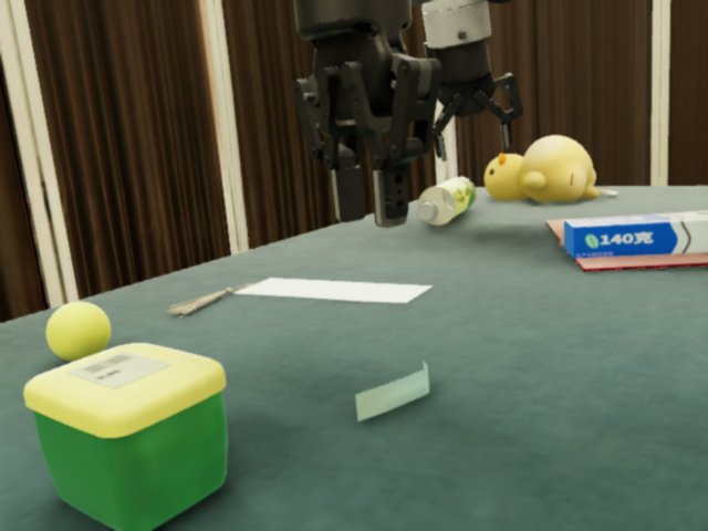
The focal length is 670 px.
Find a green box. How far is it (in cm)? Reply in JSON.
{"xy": [131, 453], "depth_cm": 29.6}
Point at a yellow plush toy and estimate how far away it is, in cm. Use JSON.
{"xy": [510, 179], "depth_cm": 121.5}
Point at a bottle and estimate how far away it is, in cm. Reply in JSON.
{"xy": [459, 189], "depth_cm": 107.7}
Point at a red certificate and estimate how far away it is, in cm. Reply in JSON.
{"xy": [703, 258], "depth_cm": 69.6}
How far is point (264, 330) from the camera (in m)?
0.604
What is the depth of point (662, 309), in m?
0.563
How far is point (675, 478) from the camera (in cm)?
32.0
